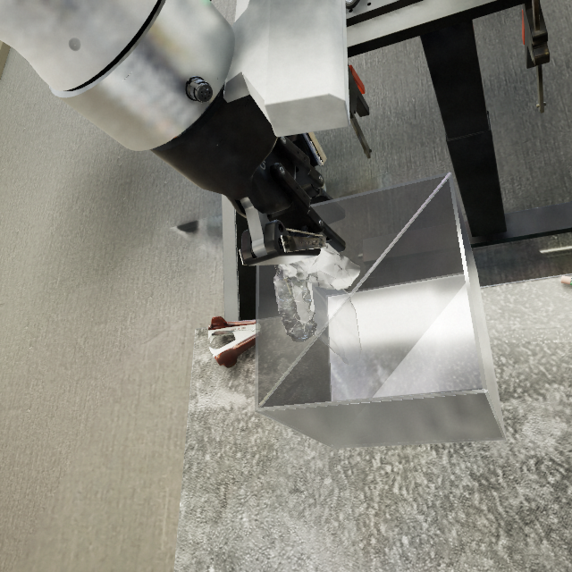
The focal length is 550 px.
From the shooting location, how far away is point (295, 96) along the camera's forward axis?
0.235 meters

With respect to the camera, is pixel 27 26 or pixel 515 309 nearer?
pixel 27 26

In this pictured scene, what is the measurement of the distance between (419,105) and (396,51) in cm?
25.3

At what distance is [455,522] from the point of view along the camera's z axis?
42.7 cm

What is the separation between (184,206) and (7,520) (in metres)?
1.147

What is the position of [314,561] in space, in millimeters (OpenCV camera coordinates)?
(24, 231, 459)

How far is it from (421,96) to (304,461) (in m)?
1.449

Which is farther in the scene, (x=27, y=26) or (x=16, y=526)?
(x=16, y=526)

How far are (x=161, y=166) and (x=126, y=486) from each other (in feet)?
3.696

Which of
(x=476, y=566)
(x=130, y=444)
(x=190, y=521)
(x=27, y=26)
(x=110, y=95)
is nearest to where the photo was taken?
(x=27, y=26)

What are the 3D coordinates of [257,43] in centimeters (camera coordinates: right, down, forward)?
(-1.3, -11.6, 26.2)

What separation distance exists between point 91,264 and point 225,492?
1.638 meters

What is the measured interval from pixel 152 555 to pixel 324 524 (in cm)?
117.3

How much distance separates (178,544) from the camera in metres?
0.514

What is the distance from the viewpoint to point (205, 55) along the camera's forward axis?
0.262 metres

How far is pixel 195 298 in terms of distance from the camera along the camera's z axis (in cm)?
173.0

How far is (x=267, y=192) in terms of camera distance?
1.115ft

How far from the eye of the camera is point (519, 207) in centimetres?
140.7

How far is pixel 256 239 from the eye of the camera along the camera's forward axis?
1.111ft

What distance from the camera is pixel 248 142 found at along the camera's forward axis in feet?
1.000

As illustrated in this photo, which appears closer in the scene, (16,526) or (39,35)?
(39,35)

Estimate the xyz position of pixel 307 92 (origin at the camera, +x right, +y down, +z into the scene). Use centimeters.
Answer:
(0.9, -8.3, 23.4)

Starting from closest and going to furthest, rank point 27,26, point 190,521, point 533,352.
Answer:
point 27,26 → point 533,352 → point 190,521
